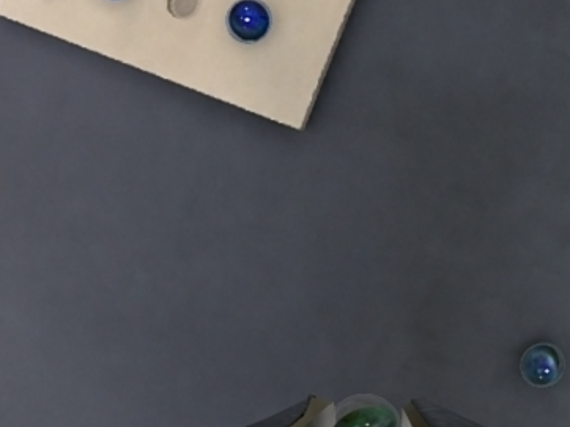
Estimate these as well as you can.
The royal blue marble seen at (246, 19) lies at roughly 14 centimeters from the camera.
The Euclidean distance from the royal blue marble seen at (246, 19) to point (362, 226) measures 7 centimeters.
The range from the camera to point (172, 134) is 17 centimeters.
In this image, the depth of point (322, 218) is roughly 16 centimeters.
